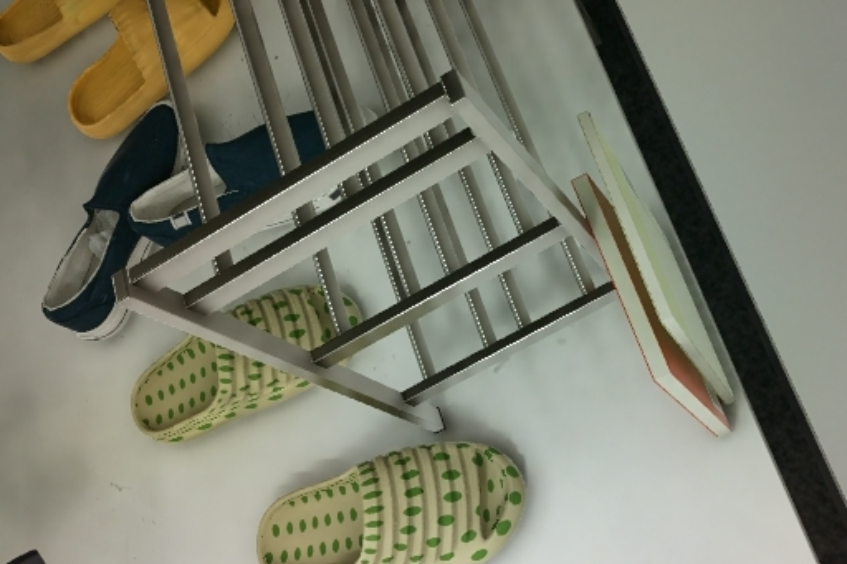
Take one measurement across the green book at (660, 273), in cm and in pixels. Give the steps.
Real size: about 20.2 cm
Edge pixels: (596, 124), (706, 381)
Apparent size = sqrt((706 - 596)^2 + (381 - 124)^2) = 280 px
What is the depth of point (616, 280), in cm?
71.0
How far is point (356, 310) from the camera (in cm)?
100.8
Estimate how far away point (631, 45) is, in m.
1.787
